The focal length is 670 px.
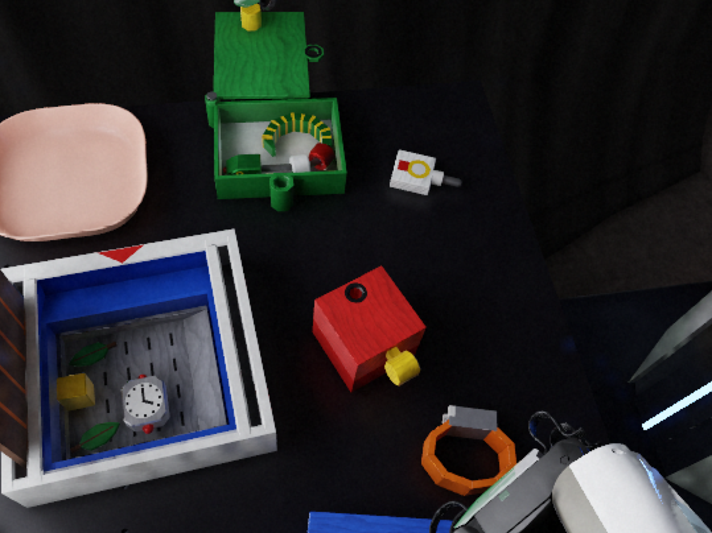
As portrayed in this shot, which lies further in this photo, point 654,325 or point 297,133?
point 654,325

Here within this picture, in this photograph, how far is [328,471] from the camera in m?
0.46

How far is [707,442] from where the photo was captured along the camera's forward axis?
89.3 centimetres

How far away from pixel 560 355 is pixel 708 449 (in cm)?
50.4

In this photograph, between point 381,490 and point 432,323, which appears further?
point 432,323

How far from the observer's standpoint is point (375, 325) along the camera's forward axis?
0.46 meters

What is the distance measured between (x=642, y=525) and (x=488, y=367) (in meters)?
0.26

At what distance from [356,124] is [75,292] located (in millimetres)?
288

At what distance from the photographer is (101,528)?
43.2 centimetres

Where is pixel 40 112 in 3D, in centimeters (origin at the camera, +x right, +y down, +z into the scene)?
(-27.2, -13.2, 56.9)

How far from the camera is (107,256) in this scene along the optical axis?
0.48 meters

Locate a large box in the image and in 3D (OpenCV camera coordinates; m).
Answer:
[52,289], at (-0.219, 0.017, 0.478)

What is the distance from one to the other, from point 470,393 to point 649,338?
71.3cm

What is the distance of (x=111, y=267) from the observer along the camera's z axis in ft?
1.56

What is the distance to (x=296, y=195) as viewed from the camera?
0.58m

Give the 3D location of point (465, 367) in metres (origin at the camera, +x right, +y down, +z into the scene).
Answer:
(0.082, 0.076, 0.511)

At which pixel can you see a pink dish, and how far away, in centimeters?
(32, 168), 56.4 centimeters

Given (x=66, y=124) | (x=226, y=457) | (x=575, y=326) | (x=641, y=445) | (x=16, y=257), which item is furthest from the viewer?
(x=575, y=326)

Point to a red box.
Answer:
(359,351)

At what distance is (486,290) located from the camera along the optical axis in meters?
0.55
